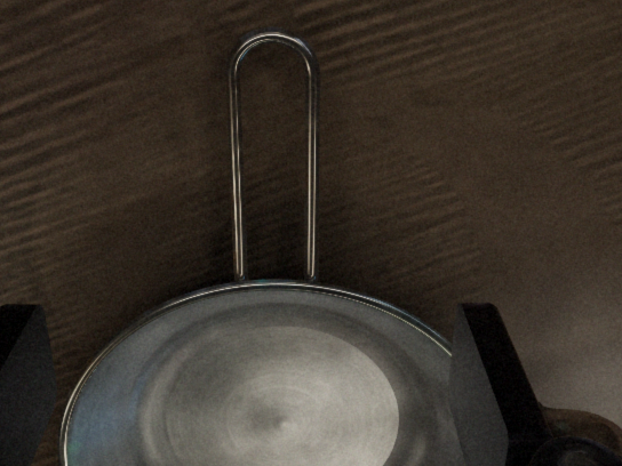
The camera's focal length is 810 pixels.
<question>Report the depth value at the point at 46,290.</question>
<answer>Estimated at 25.1 centimetres.</answer>
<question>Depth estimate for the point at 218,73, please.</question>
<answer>It's 22.0 centimetres away.</answer>
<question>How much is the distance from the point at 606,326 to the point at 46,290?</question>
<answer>Best guess: 17.6 centimetres.</answer>
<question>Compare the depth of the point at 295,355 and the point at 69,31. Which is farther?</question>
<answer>It would be the point at 295,355.</answer>
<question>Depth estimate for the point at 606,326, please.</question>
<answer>Somewhere near 25.7 centimetres.</answer>
